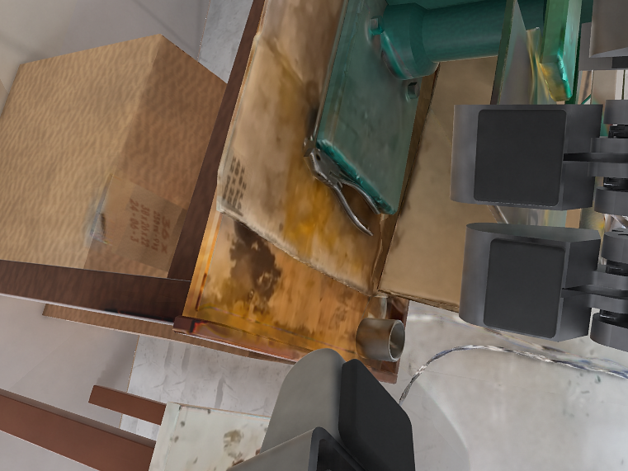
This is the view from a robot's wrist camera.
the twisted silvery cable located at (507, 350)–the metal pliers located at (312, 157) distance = 544 mm
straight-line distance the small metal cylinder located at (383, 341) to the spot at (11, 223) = 696 mm
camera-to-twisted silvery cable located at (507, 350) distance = 1012 mm
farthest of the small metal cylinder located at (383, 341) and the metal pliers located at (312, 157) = the small metal cylinder
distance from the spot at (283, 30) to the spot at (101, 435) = 528 mm
